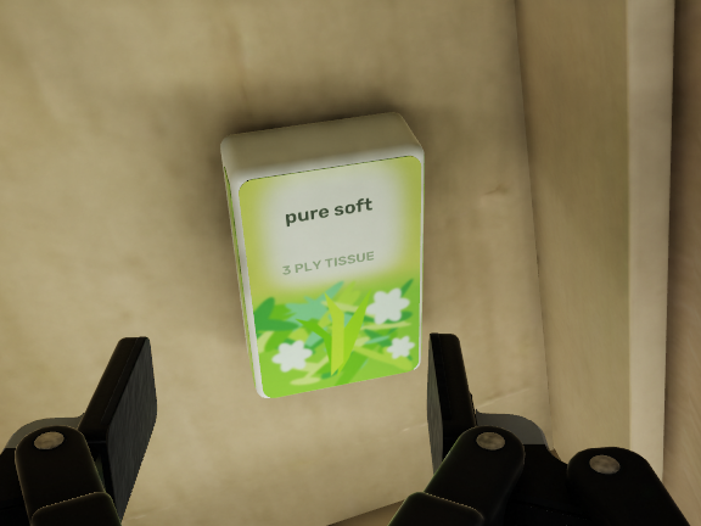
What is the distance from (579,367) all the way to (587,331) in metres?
0.02

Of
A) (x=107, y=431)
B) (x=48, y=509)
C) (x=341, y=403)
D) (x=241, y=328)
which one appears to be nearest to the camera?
(x=48, y=509)

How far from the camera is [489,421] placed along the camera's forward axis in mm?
171

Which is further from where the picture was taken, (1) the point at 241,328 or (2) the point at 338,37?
(1) the point at 241,328

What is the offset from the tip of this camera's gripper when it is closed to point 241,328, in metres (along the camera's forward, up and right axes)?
(0.076, 0.002, -0.020)

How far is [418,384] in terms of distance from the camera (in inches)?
12.44

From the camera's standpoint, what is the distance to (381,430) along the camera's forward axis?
0.33 meters

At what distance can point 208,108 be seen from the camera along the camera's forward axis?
0.786 ft

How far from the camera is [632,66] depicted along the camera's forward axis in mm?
188

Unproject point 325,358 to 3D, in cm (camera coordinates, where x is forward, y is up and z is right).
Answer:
(26.5, -2.8, -0.7)

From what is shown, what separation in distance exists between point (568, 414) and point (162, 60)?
183 mm

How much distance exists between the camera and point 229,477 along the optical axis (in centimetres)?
32.0

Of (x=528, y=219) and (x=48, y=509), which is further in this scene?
(x=528, y=219)

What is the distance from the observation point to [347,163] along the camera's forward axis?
0.23 meters

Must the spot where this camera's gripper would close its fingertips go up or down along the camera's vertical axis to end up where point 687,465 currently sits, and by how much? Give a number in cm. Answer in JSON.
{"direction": "down", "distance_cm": 3.6}

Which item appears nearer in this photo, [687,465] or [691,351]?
[691,351]

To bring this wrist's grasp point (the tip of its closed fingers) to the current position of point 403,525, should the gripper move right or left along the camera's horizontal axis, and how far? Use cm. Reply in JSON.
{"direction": "right", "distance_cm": 2.1}

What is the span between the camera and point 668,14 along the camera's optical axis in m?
0.18

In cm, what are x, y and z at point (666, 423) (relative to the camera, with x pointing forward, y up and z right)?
(26.3, -4.6, 9.1)

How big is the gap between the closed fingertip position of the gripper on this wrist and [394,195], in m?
0.06

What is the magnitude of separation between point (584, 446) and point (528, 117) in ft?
0.39

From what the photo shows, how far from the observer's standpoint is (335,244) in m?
0.24

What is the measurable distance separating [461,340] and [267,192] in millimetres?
108

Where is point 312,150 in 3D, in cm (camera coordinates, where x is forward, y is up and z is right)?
(23.4, 2.9, -1.0)

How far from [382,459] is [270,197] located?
0.14 m

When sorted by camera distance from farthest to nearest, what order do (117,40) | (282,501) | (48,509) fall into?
(282,501)
(117,40)
(48,509)

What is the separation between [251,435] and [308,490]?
38mm
